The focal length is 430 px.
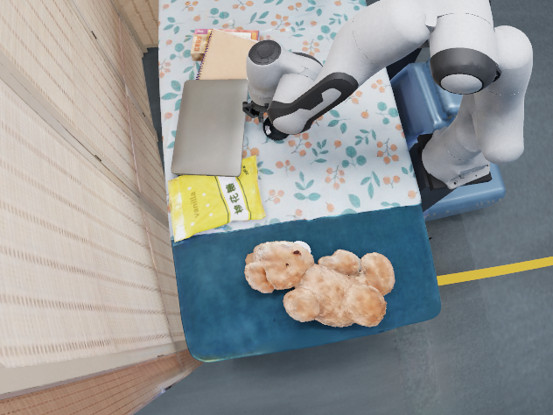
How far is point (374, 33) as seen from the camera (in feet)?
2.09

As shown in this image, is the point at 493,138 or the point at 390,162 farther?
the point at 390,162

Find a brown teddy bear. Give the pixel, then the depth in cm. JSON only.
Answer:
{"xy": [325, 281], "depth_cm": 104.5}

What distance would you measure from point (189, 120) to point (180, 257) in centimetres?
39.2

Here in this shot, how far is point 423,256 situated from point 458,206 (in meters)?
0.62

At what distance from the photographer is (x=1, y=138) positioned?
0.54m

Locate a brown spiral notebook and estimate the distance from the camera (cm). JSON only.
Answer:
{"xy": [219, 63], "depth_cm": 124.6}

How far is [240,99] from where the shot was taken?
1218mm

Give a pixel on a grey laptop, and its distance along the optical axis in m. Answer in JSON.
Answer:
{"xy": [194, 150], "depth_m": 1.185}

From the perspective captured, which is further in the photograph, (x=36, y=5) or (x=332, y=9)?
(x=332, y=9)

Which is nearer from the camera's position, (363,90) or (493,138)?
(493,138)

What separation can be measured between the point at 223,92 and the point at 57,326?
2.800 ft

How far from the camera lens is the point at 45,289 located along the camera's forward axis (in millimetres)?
568

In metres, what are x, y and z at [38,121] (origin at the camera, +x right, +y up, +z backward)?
(-0.436, 0.156, -0.689)

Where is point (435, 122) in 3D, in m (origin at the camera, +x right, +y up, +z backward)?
(0.511, 0.279, -1.302)

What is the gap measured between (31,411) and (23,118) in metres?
0.46

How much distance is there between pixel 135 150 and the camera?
1474 mm

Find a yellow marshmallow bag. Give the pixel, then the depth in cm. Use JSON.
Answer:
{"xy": [198, 200], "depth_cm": 116.6}

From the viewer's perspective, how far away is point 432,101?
1.32 meters

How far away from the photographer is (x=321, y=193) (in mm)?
1197

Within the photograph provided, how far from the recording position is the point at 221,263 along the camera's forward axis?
1.15 m
